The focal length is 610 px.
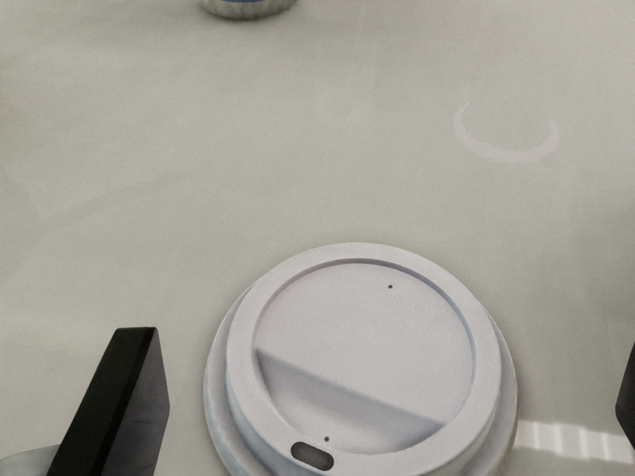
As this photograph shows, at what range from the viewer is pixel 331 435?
0.161 m

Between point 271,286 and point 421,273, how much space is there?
0.046 m

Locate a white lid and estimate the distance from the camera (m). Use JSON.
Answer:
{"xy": [409, 387], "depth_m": 0.163}

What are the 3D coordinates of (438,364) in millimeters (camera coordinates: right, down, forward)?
(33, 35, 167)

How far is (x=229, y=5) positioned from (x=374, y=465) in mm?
246

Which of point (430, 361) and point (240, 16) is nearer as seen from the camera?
point (430, 361)

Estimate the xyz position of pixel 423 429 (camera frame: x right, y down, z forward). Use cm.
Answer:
(2.7, 5.0, 15.7)

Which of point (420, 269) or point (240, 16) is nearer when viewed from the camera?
point (420, 269)

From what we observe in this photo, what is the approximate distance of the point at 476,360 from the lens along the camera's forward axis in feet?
0.543

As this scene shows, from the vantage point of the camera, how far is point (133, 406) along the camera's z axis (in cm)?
9.3

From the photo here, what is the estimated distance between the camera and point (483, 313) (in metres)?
0.175

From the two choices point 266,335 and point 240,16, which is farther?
point 240,16

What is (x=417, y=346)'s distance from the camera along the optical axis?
0.171m

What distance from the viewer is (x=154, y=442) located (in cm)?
10.5

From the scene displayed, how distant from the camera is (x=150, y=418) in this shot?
101mm

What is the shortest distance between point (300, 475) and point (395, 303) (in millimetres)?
57

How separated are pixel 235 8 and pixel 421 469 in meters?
0.249

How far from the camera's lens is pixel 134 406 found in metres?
0.093
